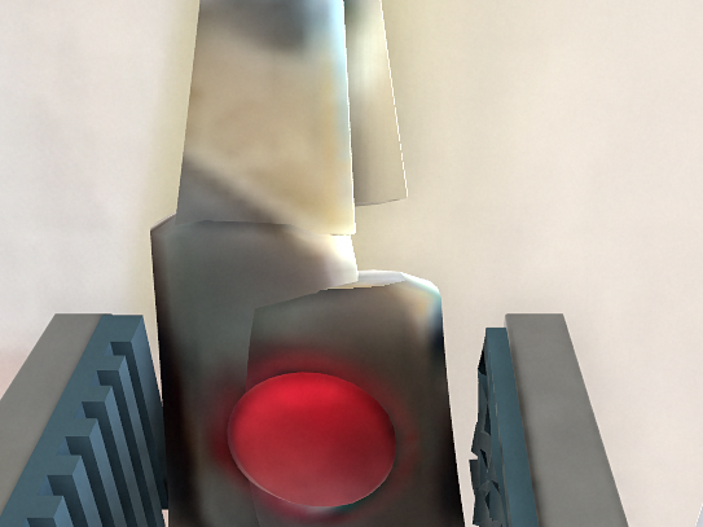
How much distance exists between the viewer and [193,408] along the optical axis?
0.282ft

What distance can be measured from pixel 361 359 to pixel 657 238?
2.95 inches

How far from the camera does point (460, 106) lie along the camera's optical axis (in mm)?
133

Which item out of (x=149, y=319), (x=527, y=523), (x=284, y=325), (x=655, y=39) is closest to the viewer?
(x=527, y=523)

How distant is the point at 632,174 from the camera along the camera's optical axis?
0.437ft

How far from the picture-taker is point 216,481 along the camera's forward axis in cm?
8.7

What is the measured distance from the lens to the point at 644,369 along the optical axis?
142 millimetres

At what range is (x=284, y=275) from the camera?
3.20 inches

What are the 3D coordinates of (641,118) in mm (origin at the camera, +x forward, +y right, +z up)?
(131, 48, 24)

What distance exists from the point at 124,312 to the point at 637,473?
9.7cm

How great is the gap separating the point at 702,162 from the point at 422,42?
0.165 ft

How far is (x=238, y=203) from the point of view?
81 millimetres

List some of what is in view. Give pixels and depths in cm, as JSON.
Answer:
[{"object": "scissors", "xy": [250, 412], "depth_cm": 8.2}]

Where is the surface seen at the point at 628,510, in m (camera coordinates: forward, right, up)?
(0.149, 0.051, -0.045)

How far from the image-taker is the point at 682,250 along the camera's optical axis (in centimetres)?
13.5

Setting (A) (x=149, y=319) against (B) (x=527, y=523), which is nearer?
(B) (x=527, y=523)

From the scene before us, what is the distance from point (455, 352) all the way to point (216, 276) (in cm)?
7.2

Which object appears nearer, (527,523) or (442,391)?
(527,523)
